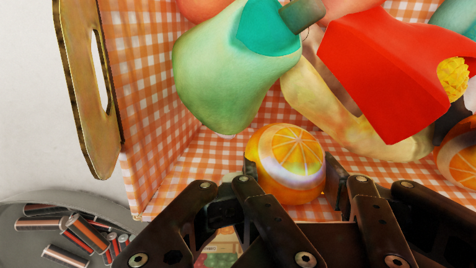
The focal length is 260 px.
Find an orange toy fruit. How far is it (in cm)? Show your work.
Position in the image: (277, 146)
Endpoints: (270, 124), (308, 202)
Size in the image = √((308 - 270)² + (202 - 124)²) = 87 px
Physical size ≈ 5.2 cm
Depth = focal length · physical size / size in the image = 260 · 5.2 / 87 = 15.5 cm
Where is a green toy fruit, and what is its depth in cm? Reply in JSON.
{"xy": [251, 33], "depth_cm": 11.9}
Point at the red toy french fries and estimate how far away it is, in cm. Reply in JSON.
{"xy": [408, 77], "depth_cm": 11.2}
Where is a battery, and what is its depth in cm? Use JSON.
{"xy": [25, 225], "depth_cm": 26.3}
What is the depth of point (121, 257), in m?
0.08
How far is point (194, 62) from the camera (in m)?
0.13
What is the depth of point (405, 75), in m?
0.11
